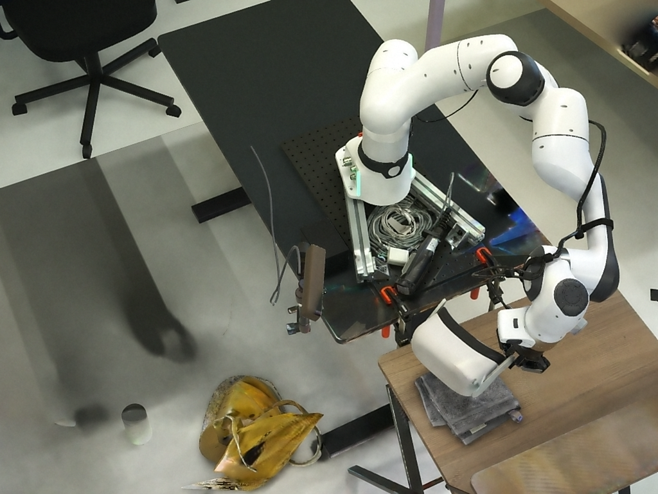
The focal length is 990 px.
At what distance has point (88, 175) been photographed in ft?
11.850

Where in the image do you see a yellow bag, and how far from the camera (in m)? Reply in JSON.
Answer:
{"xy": [259, 424], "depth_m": 2.689}

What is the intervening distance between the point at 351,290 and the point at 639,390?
0.699m

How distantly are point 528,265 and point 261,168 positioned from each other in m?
0.943

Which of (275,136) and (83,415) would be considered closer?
(275,136)

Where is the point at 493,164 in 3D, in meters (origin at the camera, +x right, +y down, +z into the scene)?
(0.604, -0.301, 3.653)

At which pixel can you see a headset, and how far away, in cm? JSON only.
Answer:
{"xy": [429, 341], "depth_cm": 212.1}

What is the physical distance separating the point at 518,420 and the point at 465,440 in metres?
0.130

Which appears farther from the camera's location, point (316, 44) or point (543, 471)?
point (316, 44)

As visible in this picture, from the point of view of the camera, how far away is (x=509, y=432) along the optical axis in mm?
2195

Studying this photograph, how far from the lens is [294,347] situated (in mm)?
3163

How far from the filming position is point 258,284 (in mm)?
3313

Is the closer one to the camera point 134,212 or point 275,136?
point 275,136

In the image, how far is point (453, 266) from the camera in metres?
2.410

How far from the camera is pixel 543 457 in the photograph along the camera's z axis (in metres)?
2.019

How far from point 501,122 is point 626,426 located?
75.69 inches

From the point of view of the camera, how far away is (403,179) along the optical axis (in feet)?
8.003

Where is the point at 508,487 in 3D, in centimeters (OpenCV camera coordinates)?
(35.7, 47.9, 197.8)

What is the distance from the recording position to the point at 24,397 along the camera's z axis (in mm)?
3046
